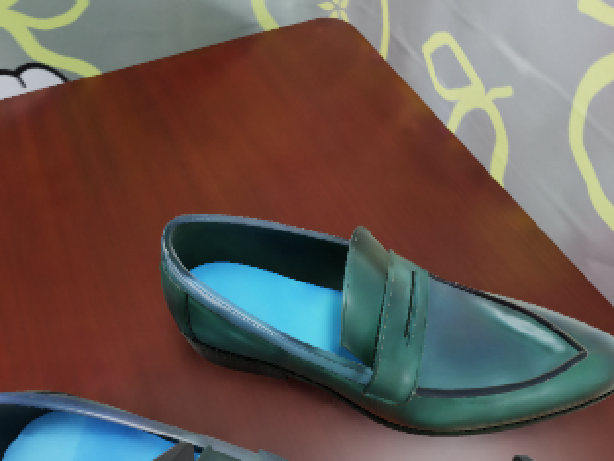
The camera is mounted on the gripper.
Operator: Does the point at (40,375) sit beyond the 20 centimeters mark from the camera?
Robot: Yes
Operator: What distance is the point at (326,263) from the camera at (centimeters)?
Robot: 30 centimeters
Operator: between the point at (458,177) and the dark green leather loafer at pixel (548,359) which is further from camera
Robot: The point at (458,177)
